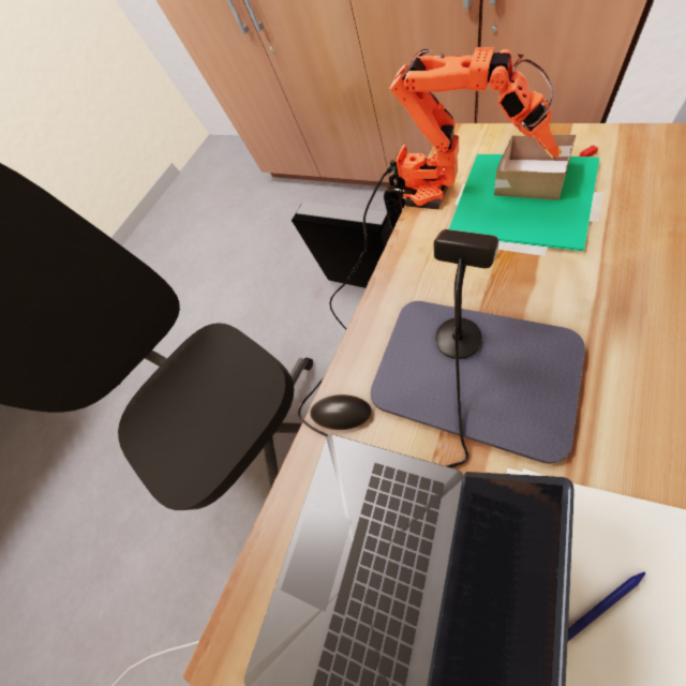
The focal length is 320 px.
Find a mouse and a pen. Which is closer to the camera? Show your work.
Mouse: at (357, 414), depth ≈ 51.3 cm
Pen: at (616, 594), depth ≈ 36.4 cm
Comparison: 36.4 < 51.3
Closer to the camera: pen
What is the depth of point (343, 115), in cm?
148.0
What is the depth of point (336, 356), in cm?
60.0
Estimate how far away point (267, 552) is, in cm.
47.6
